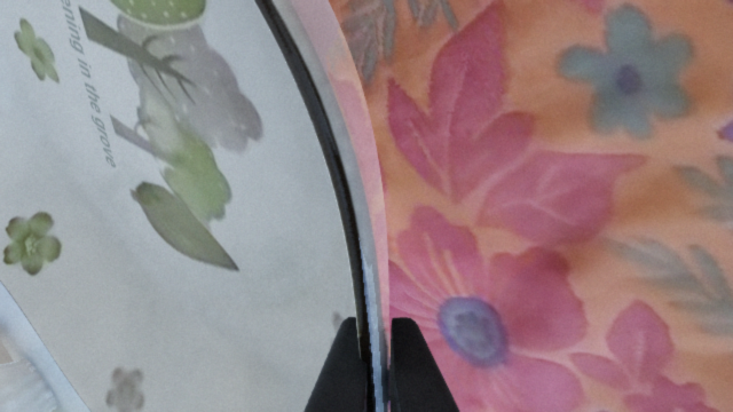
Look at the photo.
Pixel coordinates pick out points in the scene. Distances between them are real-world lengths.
> The spot at <438, 133> is how far from the spot at <351, 313>? Tell me briefly.
Roughly 11.9 centimetres.
> Give me the depth of the spot at <724, 222>. Tell me briefly.
Maybe 20.6 centimetres.
> how much farther is the spot at <438, 133> compared to the spot at <628, 215>
Tell me briefly.
Estimated 3.7 centimetres.
> What's the distance to the spot at <351, 313> from the camera position? Tell me briefly.
The depth is 15.7 centimetres.
> The spot at <56, 262> and the spot at <254, 218>: which is further from the camera? Tell me briefly.
the spot at <56, 262>
> Can you tell how far the spot at <578, 21> is from the camera? Tell me briefly.
Its depth is about 20.8 centimetres.
